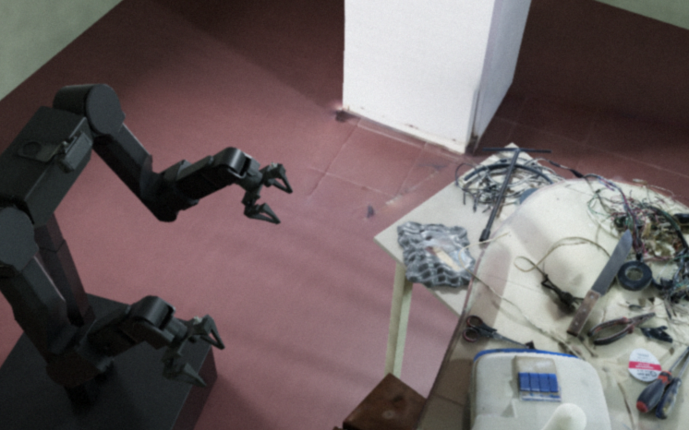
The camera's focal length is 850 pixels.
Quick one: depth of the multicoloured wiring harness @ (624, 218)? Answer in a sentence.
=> The range from the camera to the multicoloured wiring harness @ (624, 218) is 6.5 ft.
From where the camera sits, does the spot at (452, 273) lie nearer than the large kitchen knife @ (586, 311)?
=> No.
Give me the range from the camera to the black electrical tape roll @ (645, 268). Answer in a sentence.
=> In camera coordinates, the black electrical tape roll @ (645, 268) has a depth of 6.2 ft.
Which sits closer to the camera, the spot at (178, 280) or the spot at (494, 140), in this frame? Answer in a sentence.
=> Of the spot at (178, 280) and the spot at (494, 140), the shallower in depth is the spot at (178, 280).
